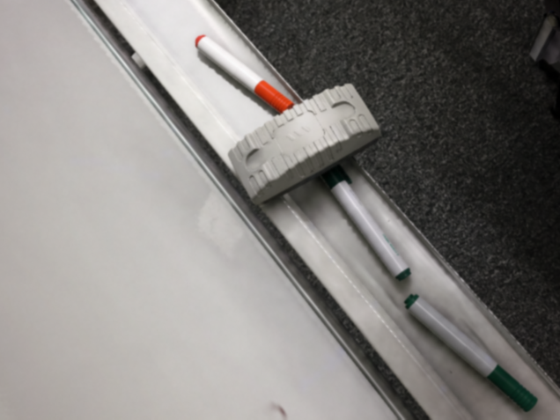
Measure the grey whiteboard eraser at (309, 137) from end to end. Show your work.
Real span ≈ 13.5 cm
Opposite edges: (239, 178), (366, 106)
Apparent span = √((366 − 239)² + (178 − 106)²) = 146 px
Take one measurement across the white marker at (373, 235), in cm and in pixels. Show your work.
Real span ≈ 11.0 cm
Opposite edges: (337, 184), (405, 278)
Apparent span = √((405 − 337)² + (278 − 184)²) = 116 px
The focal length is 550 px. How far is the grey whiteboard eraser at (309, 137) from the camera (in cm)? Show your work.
Distance = focal length × real span ÷ apparent span = 550 × 13.5 ÷ 146 = 50.9 cm
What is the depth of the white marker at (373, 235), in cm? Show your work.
Distance = focal length × real span ÷ apparent span = 550 × 11.0 ÷ 116 = 52.2 cm
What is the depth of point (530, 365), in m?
0.49
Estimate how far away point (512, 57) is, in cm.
113.8
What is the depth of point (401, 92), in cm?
120.5
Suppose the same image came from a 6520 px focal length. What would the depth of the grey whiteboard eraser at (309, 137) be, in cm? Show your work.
Distance = focal length × real span ÷ apparent span = 6520 × 13.5 ÷ 146 = 602.9 cm
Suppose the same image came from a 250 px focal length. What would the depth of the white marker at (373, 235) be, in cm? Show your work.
Distance = focal length × real span ÷ apparent span = 250 × 11.0 ÷ 116 = 23.7 cm
